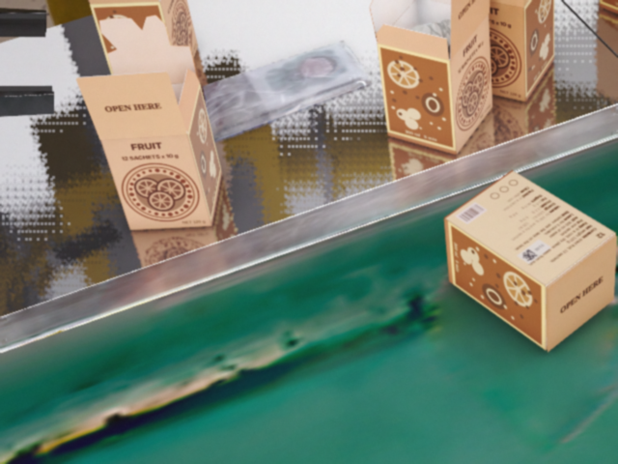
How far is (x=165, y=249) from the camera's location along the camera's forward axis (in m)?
1.032

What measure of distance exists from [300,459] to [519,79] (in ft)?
1.398

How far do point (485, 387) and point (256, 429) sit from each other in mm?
169

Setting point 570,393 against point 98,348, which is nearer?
point 570,393

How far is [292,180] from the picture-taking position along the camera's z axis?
1074 mm

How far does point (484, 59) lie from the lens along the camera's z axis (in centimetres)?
105.8

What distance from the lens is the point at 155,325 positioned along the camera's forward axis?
969 mm

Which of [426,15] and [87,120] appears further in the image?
[87,120]

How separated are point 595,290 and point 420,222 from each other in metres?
0.174

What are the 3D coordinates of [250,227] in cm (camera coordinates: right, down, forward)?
(-5.0, -0.4, 103.7)

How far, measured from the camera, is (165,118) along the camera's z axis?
959 mm

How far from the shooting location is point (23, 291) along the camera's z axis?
1.019m

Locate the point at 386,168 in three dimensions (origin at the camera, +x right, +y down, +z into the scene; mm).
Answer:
(68, -56, 1068)

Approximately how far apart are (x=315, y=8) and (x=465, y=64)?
11.29 inches

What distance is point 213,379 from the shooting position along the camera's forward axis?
92.1cm

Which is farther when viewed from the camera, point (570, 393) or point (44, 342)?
point (44, 342)

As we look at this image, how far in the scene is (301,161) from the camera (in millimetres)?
1091
